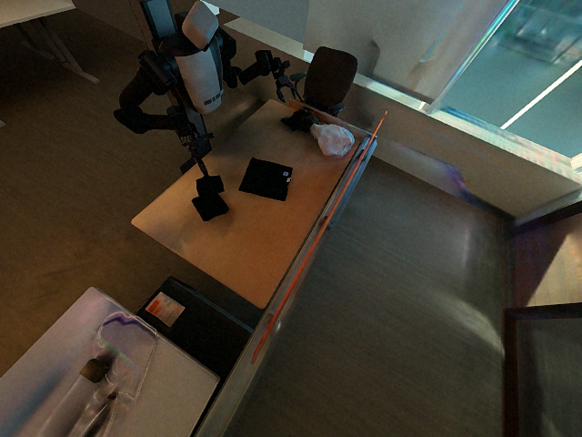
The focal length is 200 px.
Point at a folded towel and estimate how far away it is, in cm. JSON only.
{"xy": [217, 185], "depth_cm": 113.2}
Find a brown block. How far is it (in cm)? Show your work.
Pixel: (92, 370)
Opposite edges: (85, 364), (103, 376)
Size in the image = sqrt((103 - 85)**2 + (376 - 364)**2) = 22 px
True size ~ 8.8 cm
Depth = focal length * true size / size in the image = 200 * 8.8 / 22 = 80.0 cm
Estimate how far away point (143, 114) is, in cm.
106.3
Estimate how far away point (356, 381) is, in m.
1.516
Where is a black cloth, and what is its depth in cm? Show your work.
Pixel: (269, 179)
Opposite edges: (245, 173), (288, 184)
Size in the image = sqrt((288 - 245)**2 + (184 - 173)**2) = 44 px
True size ~ 31.0 cm
Depth = focal length * true size / size in the image = 200 * 31.0 / 44 = 140.9 cm
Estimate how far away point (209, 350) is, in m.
1.008
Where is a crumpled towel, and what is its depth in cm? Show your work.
Pixel: (339, 144)
Opposite edges: (332, 157), (345, 133)
Size in the image = sqrt((345 - 332)**2 + (157 - 133)**2) = 27 px
True size ~ 20.7 cm
Depth = focal length * true size / size in the image = 200 * 20.7 / 27 = 153.3 cm
